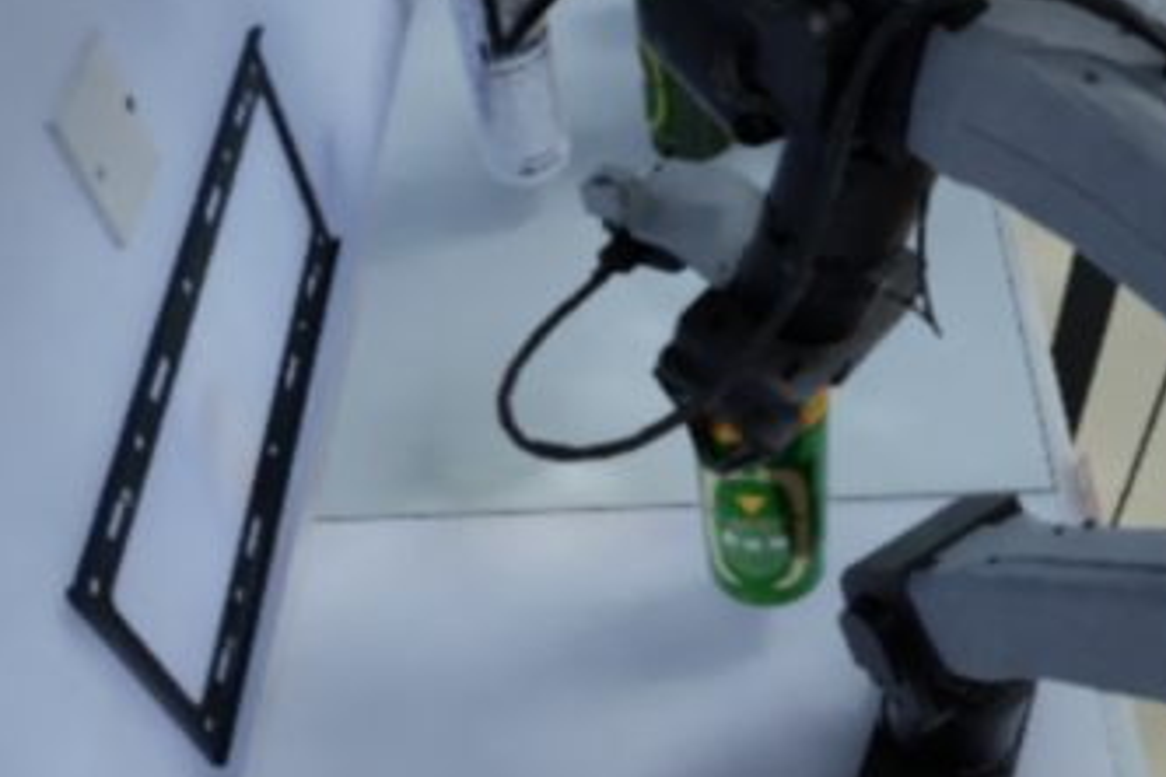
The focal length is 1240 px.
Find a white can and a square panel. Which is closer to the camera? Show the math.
White can: at (509, 103), depth ≈ 89.9 cm
Square panel: at (106, 141), depth ≈ 66.4 cm
Compare the depths: 66.4 < 89.9
Closer: square panel
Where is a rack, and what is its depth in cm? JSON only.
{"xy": [337, 383], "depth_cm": 93.9}
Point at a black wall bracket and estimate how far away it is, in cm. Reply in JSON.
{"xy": [278, 435], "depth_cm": 91.1}
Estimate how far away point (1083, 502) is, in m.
0.739
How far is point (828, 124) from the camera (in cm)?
39.7
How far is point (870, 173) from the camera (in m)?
0.431
